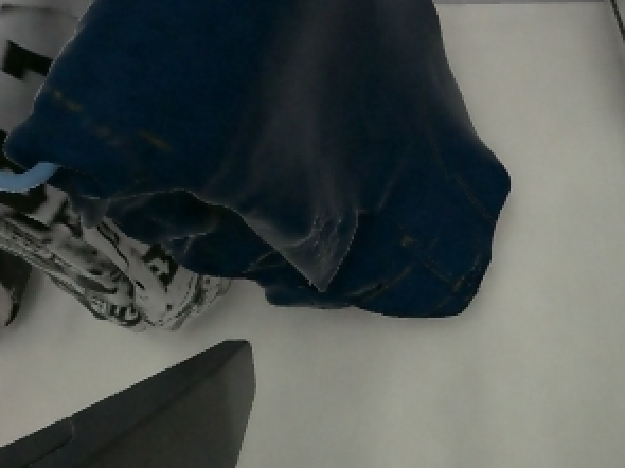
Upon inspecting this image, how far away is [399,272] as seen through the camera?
0.382 meters

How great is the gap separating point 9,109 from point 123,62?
7.6cm

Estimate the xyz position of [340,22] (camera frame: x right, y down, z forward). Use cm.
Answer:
(1.3, -9.6, 28.5)

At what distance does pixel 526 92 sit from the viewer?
0.510 meters

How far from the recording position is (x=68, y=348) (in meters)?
0.450

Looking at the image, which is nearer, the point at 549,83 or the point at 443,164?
the point at 443,164

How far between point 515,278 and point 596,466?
0.425 feet

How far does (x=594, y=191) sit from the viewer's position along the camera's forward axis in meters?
0.444

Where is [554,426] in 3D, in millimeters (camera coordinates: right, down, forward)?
(144, 116, 360)

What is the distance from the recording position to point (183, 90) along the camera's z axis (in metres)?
0.182

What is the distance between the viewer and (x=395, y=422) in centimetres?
38.0

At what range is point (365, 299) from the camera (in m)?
0.397

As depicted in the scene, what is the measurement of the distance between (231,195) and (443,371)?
0.234 meters

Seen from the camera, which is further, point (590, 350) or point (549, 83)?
point (549, 83)

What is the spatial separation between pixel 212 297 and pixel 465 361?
0.554ft

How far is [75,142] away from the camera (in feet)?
0.530

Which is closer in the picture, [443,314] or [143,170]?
[143,170]
